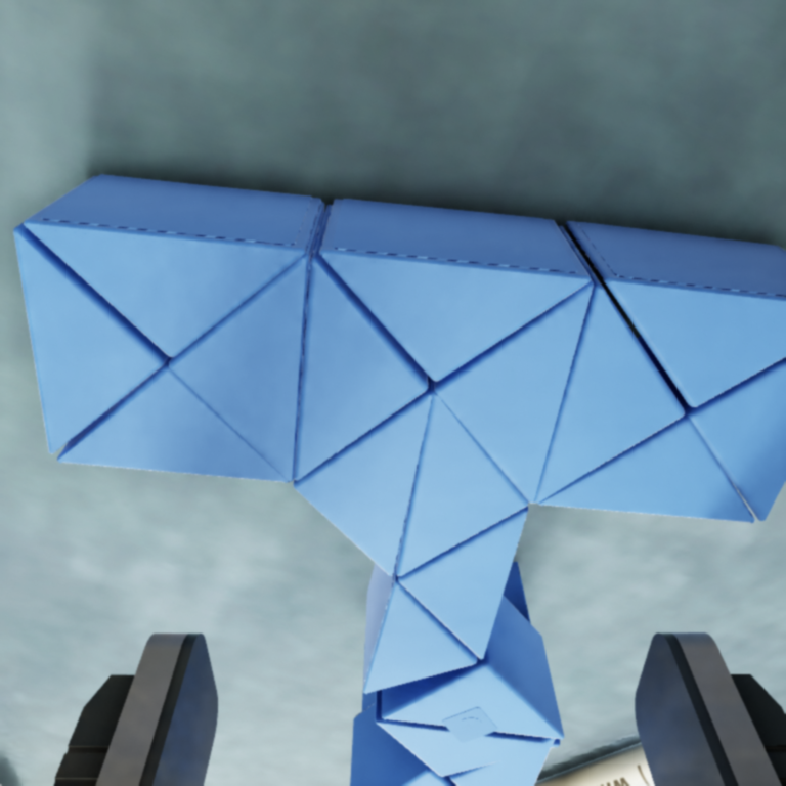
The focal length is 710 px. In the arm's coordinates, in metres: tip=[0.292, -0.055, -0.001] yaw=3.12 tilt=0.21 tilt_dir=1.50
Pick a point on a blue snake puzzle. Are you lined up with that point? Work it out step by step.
Blue snake puzzle: pixel (134, 332)
Where the gripper would land: (427, 634)
Gap right in the picture ≈ -0.036 m
Gap up in the picture ≈ 0.051 m
Picture right, in the arm's axes = (cos(yaw), sin(yaw)) = (cos(3.12), sin(3.12)) = (-1.000, 0.022)
Picture up, in the arm's axes = (-sin(yaw), cos(yaw)) = (-0.022, -1.000)
Move = gap right × picture right + gap up × picture up = -0.036 × (-1.000, 0.022) + 0.051 × (-0.022, -1.000) = (0.035, -0.052) m
Goal = tip + move = (0.292, -0.055) + (0.035, -0.052) = (0.327, -0.107) m
Length of the move = √(0.035² + (-0.052)²) = 0.063 m
Lined up (within 0.02 m)? 0.063 ≥ 0.02, so no
